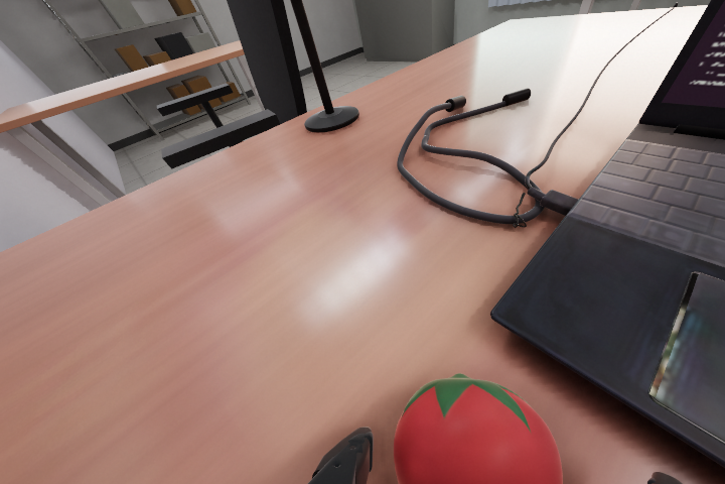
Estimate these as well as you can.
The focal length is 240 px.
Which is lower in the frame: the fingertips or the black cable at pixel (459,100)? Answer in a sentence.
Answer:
The fingertips are lower in the frame.
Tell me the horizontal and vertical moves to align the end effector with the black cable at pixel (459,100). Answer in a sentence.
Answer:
Shift 89 millimetres to the right and 310 millimetres up.
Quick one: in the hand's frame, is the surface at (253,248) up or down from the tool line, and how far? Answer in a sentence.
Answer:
The TCP, moving up or down in the gripper's own frame to center on the surface at (253,248), needs to go 96 millimetres up.
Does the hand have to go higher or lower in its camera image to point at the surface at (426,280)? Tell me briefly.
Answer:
Up.
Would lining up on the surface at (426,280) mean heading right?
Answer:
yes
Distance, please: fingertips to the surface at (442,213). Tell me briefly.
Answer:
161 millimetres away.
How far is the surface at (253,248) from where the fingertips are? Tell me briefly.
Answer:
My estimate: 192 millimetres.
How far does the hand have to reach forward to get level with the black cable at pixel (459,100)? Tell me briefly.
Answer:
Roughly 192 millimetres.
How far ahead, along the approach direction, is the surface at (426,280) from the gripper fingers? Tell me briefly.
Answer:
Looks like 59 millimetres.
